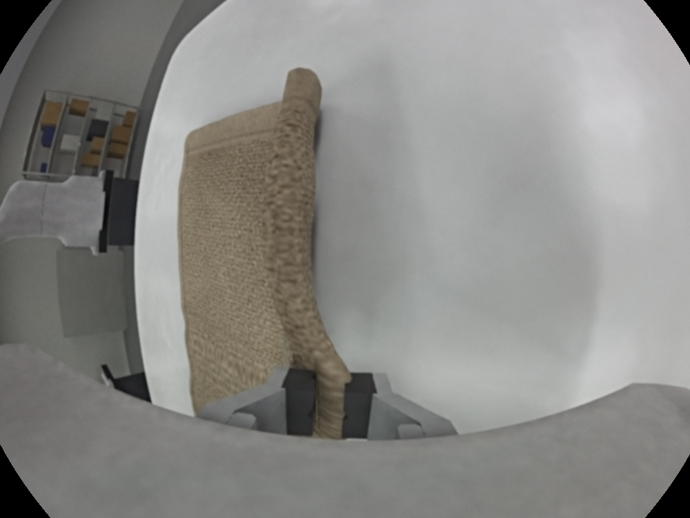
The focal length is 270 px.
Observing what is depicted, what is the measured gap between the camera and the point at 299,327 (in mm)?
86

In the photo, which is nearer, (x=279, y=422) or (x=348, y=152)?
(x=279, y=422)

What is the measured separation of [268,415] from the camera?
0.064 meters

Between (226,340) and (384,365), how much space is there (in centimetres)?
10.5

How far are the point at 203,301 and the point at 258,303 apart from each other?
0.060 m

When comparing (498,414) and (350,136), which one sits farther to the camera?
(350,136)

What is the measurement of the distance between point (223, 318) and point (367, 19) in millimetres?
206

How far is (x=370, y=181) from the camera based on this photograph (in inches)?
4.71

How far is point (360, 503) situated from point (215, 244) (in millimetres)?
165

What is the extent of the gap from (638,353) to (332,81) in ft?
0.660

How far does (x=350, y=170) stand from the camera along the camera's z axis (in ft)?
0.410

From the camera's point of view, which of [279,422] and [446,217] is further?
[446,217]

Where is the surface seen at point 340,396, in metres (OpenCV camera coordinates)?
(-0.001, 0.042, 0.075)

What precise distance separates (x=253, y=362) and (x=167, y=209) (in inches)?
7.19

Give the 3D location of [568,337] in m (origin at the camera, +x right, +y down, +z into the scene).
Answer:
(0.087, 0.031, 0.078)

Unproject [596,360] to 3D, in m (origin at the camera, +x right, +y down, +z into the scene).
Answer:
(0.101, 0.041, 0.070)

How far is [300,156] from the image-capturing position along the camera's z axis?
9.5cm

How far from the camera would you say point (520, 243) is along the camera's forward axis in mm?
89

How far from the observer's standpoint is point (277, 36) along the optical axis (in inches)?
6.05

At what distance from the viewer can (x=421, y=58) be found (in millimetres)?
104

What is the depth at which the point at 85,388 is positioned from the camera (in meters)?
0.033
